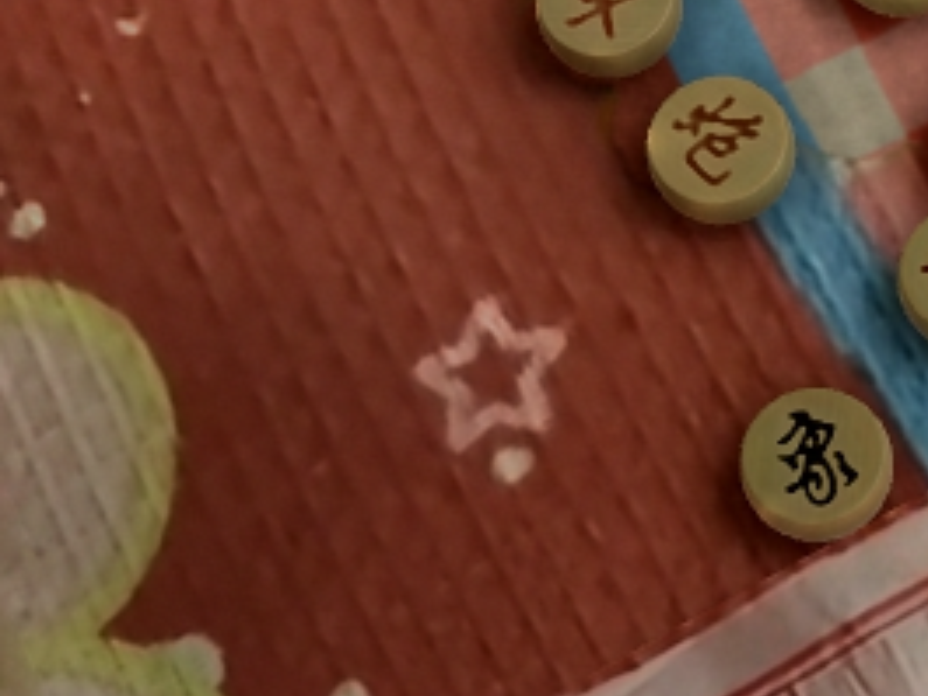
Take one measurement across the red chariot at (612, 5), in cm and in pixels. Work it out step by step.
Physical size ≈ 2.7 cm
Edge pixels: (536, 5), (682, 5)
Size in the image = 682 − 536 = 146 px
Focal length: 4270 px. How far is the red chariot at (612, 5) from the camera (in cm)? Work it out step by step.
Depth = focal length × physical size / size in the image = 4270 × 2.7 / 146 = 79.0 cm
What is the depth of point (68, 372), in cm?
76.7
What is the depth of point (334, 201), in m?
0.775
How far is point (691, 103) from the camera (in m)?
0.764
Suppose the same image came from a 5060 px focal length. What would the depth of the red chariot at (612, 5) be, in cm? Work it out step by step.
Depth = focal length × physical size / size in the image = 5060 × 2.7 / 146 = 93.6 cm
